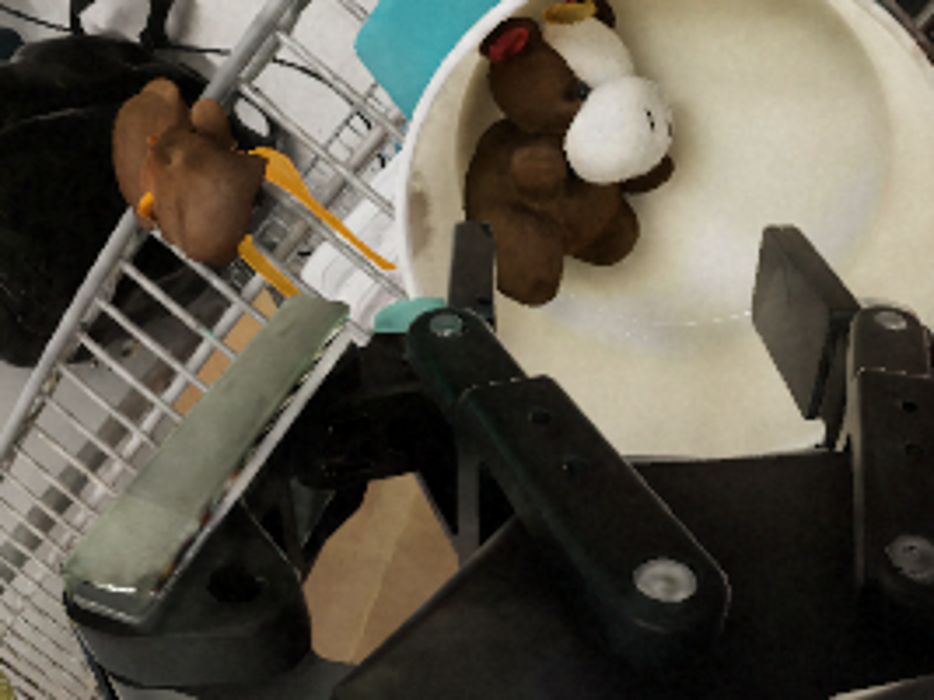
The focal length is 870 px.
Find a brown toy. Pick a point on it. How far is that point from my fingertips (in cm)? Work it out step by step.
Where the fingertips would meet: at (622, 262), depth ≈ 17.2 cm
Brown toy: at (571, 92), depth ≈ 19.0 cm
Forward = object depth − fingertip depth = 19.0 − 17.2 = 1.8 cm
Right of the fingertips ≈ -0.9 cm
Down from the fingertips ≈ -3.7 cm
Total distance = √(forward² + right² + down²) = √(1.8² + (-0.9)² + (-3.7)²) = 4.2 cm
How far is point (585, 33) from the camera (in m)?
0.192
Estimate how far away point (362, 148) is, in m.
0.248
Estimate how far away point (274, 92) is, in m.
1.018
